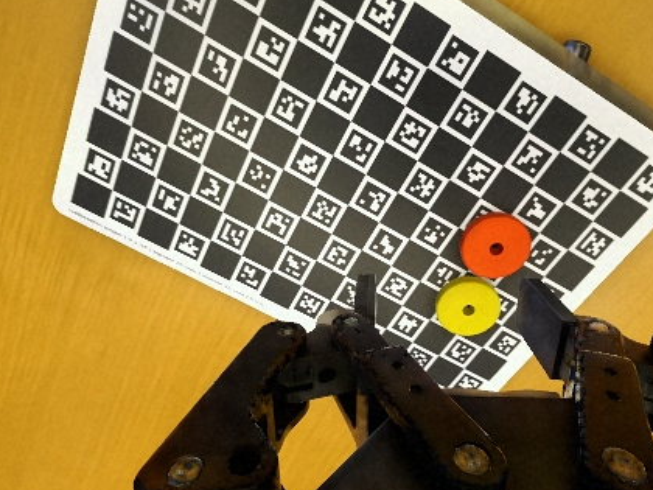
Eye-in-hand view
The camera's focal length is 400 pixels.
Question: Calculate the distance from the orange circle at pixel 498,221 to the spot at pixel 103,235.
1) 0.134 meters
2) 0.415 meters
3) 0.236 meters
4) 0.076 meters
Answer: 3) 0.236 meters

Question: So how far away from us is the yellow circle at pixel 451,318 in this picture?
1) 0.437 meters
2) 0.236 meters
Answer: 2) 0.236 meters

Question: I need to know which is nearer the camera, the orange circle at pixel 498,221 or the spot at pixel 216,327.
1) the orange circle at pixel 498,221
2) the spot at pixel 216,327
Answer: 1) the orange circle at pixel 498,221

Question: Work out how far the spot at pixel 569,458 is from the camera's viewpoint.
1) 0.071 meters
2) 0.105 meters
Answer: 1) 0.071 meters

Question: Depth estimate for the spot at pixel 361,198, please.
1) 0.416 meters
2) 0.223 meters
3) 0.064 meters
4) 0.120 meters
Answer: 2) 0.223 meters

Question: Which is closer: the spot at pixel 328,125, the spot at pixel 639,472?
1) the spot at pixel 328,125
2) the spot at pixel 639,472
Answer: 2) the spot at pixel 639,472

